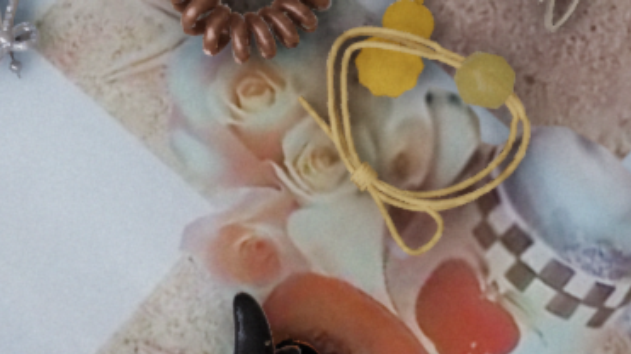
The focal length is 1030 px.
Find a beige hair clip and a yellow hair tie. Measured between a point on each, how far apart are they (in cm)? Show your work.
Beige hair clip: pixel (563, 21), depth ~ 26.3 cm
Yellow hair tie: pixel (402, 22), depth ~ 26.1 cm
Offset in the image plane ~ 4.1 cm
Depth offset = 26.3 - 26.1 = 0.2 cm
Total distance = sqrt(offset in the image plane**2 + depth offset**2) = sqrt(4.1**2 + 0.2**2) = 4.1 cm
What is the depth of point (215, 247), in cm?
25.7
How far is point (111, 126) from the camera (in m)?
0.260
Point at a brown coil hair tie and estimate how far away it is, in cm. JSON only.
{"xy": [228, 26], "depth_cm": 25.3}
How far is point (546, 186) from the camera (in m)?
0.262
